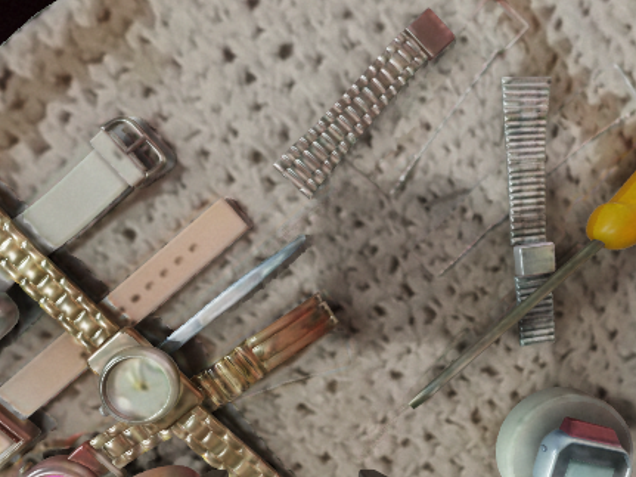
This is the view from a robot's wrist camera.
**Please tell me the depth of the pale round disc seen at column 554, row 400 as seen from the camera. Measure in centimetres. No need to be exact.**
The depth is 14 cm.

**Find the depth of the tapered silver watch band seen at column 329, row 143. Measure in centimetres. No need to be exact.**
Depth: 13 cm.

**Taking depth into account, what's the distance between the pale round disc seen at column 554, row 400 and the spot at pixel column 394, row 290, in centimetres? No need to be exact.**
Best guess: 8 cm.

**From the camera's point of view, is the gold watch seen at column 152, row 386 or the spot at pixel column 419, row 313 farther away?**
My answer is the spot at pixel column 419, row 313.

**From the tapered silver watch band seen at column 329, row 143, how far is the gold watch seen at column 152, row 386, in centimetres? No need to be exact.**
I get 12 cm.

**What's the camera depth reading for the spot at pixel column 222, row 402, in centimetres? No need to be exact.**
Roughly 13 cm.

